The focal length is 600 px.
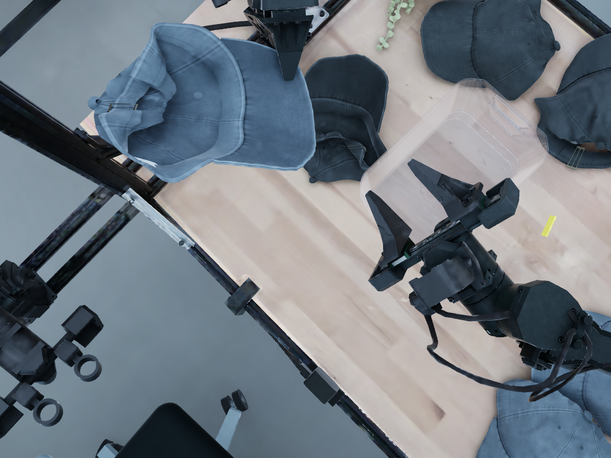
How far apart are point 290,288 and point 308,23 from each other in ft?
1.514

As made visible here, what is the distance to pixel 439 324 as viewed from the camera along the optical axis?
953 mm

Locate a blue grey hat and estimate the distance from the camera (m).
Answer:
[152,115], 0.615 m

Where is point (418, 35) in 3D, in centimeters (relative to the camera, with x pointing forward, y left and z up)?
(102.8, -19.5, 33.3)

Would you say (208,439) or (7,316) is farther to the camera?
(208,439)

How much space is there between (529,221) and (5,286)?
80.3 cm

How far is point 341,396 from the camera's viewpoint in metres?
0.942

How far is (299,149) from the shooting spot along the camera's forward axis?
26.16 inches

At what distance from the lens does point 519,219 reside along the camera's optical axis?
0.969 metres

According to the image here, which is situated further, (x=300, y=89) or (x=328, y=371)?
(x=328, y=371)

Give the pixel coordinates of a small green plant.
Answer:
(393, 18)

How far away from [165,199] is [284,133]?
40.6cm

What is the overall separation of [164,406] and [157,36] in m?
0.904

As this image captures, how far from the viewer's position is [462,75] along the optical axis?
0.993 metres

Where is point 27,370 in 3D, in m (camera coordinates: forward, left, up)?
(0.751, 0.350, -0.178)

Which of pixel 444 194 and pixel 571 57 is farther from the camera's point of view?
pixel 571 57

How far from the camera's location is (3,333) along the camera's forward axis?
30.28 inches

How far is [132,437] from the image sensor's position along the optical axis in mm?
1312

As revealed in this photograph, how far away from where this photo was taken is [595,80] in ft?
3.074
